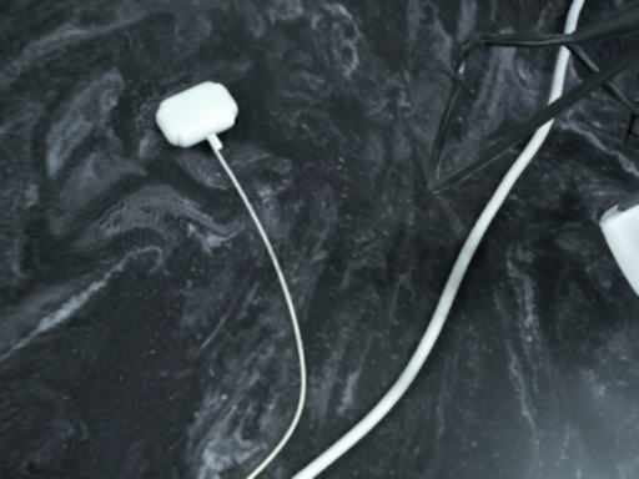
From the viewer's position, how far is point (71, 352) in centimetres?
66.0

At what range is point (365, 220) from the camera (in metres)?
0.716

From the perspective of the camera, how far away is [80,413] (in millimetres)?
640

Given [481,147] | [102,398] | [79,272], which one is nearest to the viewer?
[102,398]

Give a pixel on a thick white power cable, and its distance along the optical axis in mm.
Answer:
(388,402), 643 mm

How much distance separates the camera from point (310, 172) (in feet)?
2.407

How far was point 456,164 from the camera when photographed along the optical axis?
0.742 metres

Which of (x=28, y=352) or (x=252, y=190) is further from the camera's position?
(x=252, y=190)

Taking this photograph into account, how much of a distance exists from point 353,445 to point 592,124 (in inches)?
12.73

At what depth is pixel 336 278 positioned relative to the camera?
69.3cm

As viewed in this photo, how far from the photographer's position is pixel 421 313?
2.241 ft

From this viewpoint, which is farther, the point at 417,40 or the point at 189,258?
the point at 417,40

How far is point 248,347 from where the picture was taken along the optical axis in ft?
2.186

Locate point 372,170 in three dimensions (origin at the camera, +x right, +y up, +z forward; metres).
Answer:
(0.040, 0.053, 0.737)

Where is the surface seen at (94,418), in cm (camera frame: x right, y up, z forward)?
(-14.8, -11.8, 63.9)

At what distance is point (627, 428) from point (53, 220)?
42.8 cm

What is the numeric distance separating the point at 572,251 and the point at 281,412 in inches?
9.63

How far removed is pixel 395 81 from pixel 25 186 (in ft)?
0.975
